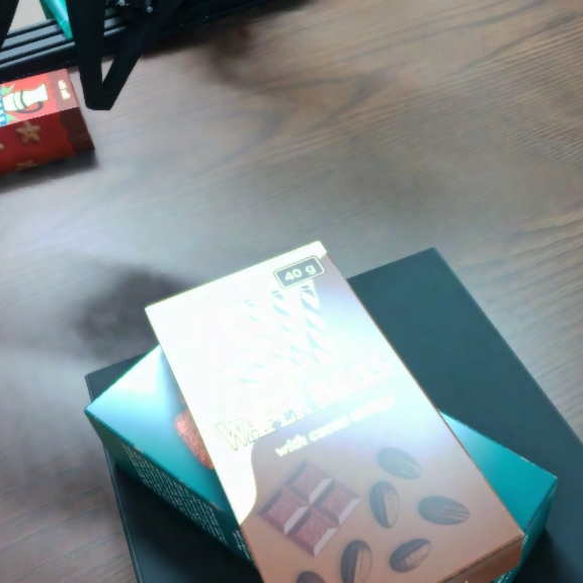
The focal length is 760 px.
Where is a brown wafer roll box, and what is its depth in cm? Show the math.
Pixel: (255, 377)
Endpoints: (222, 486), (428, 396)
Size in pixels = √((428 − 222)² + (486 − 396)²) = 225 px
Physical size ≈ 7.4 cm
Depth = focal length × physical size / size in pixels = 760 × 7.4 / 225 = 25.0 cm
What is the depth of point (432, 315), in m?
0.370
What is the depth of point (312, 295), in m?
0.296
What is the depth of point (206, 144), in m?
0.601
